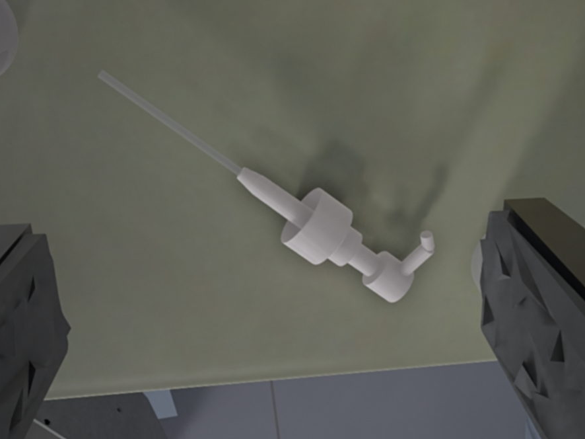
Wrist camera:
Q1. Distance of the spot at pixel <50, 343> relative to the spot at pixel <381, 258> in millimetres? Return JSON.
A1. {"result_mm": 196}

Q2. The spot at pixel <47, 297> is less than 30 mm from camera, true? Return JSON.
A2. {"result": false}

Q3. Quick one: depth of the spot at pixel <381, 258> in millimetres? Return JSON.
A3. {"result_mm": 255}

